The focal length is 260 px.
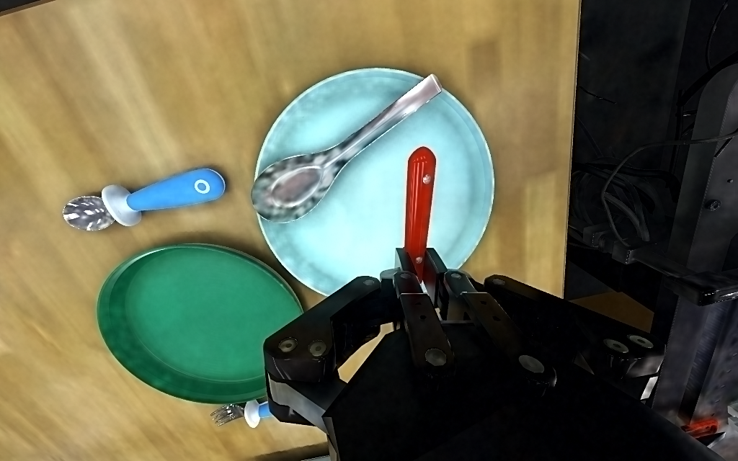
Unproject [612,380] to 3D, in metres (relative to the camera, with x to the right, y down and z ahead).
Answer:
(0.074, 0.046, 0.079)

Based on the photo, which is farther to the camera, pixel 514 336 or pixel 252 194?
pixel 252 194

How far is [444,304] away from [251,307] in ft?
0.658

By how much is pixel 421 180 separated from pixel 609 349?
10.1 cm

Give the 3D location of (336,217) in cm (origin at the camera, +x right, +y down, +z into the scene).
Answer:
(-2.8, -1.2, 22.3)

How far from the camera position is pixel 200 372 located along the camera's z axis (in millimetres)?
280

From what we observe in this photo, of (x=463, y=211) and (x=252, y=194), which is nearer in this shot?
(x=252, y=194)

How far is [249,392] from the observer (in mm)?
278

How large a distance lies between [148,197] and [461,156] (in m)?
0.244

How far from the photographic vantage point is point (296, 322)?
0.300ft

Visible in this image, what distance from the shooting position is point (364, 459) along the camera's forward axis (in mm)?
54

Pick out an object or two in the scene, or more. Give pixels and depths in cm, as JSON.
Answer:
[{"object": "blue handled utensil", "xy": [132, 204], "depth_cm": 19.5}, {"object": "red handled utensil", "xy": [426, 173], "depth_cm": 14.1}, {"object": "silver utensil", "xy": [292, 175], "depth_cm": 20.1}, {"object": "green plate", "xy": [210, 354], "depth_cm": 27.2}]

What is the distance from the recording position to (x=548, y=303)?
0.340ft

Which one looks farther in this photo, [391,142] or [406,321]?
[391,142]

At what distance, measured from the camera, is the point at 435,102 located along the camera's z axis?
189mm

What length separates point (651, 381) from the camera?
8.1 cm

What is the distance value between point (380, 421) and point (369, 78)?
18.9 cm

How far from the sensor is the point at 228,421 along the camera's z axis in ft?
0.985
